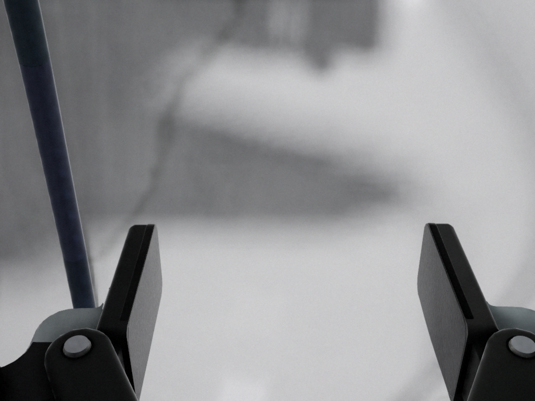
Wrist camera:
Query: Right or left: which way to slide the gripper toward the dark blue cable at 38,60?
Result: Left.
Query: Which is closer, point 32,286 or point 240,234, to the gripper fingertips?
Result: Point 240,234.
Query: left or right for point 355,391
Result: Right.
Query: How far away does the dark blue cable at 38,60 sit from the point where this was shot?
Result: 0.171m.
Query: Where along the depth axis is point 355,391, counting from the camera?
Result: 0.330m.
